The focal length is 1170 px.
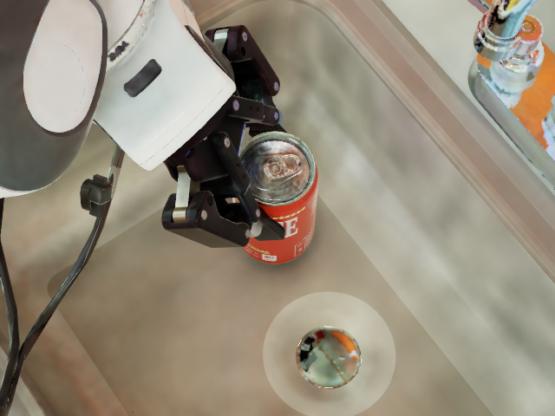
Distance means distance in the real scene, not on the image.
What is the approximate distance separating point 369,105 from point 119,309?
8.89 inches

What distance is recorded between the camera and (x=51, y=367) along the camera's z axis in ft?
2.601

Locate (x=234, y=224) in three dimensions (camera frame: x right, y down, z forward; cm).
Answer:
(-2.6, 1.0, 70.9)

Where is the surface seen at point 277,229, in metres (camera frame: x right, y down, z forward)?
(0.000, 0.014, 0.761)

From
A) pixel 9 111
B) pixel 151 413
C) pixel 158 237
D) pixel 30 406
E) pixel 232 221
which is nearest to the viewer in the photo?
pixel 9 111

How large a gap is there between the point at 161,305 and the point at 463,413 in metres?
0.221

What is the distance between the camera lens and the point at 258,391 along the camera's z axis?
79.9 cm

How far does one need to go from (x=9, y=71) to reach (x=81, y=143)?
0.057 meters

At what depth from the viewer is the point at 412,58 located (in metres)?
0.771

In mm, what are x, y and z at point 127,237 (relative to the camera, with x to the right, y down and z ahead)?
(-108, 22, 843)

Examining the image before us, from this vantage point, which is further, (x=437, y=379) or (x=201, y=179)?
(x=437, y=379)

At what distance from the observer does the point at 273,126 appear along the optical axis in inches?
30.16

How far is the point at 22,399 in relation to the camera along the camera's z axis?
674 millimetres

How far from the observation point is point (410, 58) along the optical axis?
77.1 cm

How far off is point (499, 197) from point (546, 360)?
0.405 feet

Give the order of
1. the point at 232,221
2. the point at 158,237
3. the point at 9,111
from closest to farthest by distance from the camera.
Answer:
1. the point at 9,111
2. the point at 232,221
3. the point at 158,237

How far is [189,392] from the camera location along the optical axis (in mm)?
797

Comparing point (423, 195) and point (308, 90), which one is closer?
point (423, 195)

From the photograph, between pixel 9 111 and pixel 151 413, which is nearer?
pixel 9 111

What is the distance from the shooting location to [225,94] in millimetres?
588

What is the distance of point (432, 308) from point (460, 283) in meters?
0.027

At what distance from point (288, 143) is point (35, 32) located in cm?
28.7

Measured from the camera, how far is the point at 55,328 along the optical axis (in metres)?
0.814
